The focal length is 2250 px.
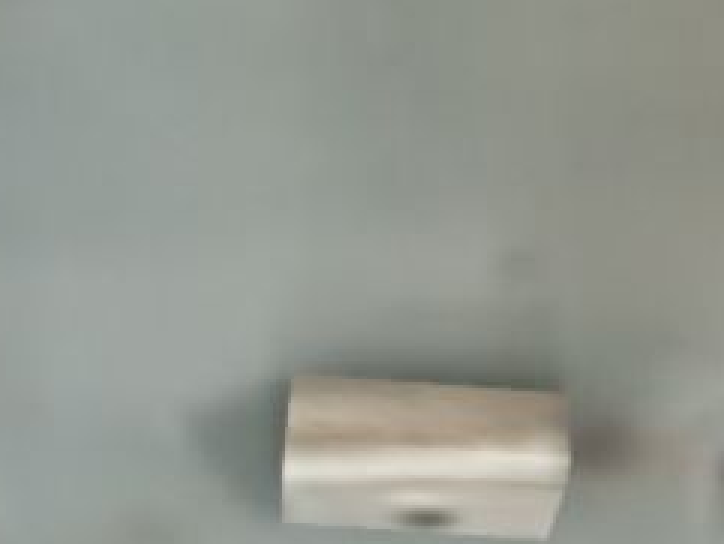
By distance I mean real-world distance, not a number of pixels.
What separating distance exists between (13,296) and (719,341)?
0.042 meters

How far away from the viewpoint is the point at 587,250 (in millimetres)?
132

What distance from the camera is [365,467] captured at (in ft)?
0.438

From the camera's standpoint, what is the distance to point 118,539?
147mm

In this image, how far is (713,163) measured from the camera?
128mm

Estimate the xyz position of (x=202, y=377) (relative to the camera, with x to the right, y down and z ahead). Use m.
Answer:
(-0.010, 0.006, 0.139)

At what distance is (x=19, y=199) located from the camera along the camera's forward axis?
13.2cm

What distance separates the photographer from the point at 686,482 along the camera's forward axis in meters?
0.143

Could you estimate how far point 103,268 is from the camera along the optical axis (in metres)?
0.135

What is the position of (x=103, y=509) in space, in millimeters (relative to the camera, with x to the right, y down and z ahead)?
(-16, 15, 146)

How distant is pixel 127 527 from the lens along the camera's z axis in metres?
0.147

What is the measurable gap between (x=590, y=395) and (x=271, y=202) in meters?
0.024

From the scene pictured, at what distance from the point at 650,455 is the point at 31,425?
0.039 m

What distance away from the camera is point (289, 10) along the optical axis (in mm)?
124

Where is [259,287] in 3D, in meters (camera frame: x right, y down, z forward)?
(-0.006, 0.001, 0.135)
